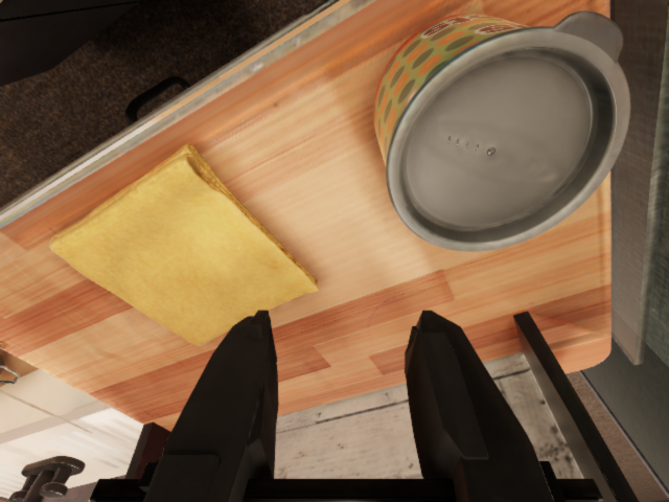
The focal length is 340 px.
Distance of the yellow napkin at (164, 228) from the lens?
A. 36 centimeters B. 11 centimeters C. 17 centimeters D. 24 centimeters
C.
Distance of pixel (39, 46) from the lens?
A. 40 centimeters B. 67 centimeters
A.
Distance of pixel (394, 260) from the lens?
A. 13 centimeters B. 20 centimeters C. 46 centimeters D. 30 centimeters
B.
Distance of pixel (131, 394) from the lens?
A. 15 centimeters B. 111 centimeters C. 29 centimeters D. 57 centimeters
C.
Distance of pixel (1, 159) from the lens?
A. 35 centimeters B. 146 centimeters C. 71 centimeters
C.
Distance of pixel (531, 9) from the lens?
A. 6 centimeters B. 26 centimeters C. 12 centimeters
C.
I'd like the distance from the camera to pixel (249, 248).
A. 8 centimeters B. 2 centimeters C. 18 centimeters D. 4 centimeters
C.
